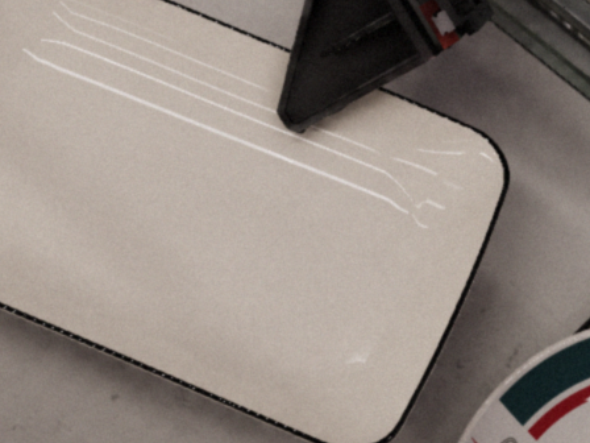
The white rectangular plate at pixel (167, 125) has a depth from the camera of 1.26 meters.
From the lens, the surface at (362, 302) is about 1.23 meters away.
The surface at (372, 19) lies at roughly 1.23 meters from the camera.
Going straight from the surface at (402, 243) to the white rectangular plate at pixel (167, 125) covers 0.11 meters.
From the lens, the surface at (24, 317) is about 1.20 meters away.
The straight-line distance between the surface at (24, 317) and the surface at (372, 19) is 0.19 meters.
